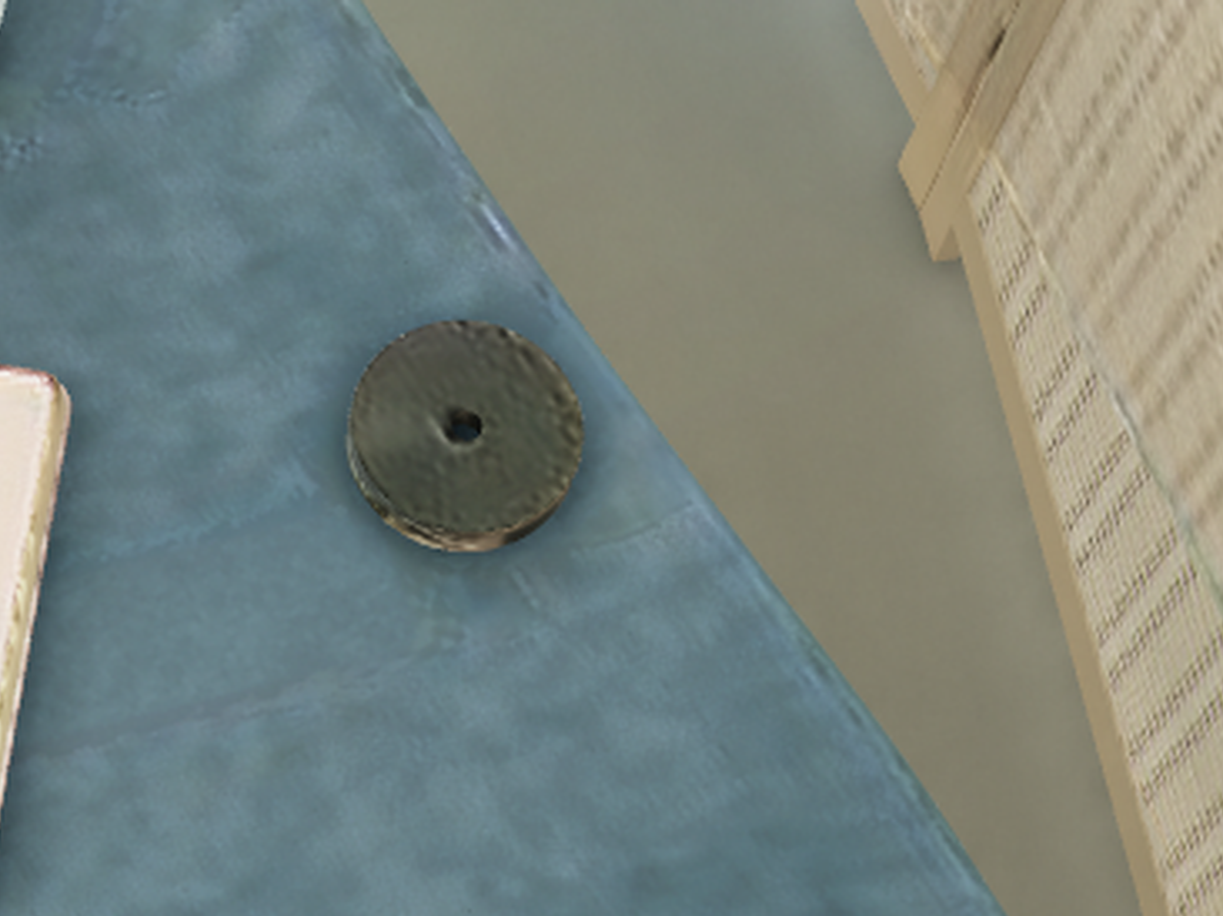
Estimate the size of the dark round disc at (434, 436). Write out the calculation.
Real size ≈ 8.2 cm
Endpoints: (348, 436), (583, 436)
Size in pixels = 583 − 348 = 235 px
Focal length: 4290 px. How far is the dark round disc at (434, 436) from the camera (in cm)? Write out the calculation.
Distance from the camera = focal length × real size / size in pixels = 4290 × 8.2 / 235 = 149.7 cm
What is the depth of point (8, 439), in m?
1.460
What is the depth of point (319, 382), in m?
1.506
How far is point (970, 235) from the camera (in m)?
2.329
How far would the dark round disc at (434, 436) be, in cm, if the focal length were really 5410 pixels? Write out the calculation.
Distance from the camera = focal length × real size / size in pixels = 5410 × 8.2 / 235 = 188.8 cm
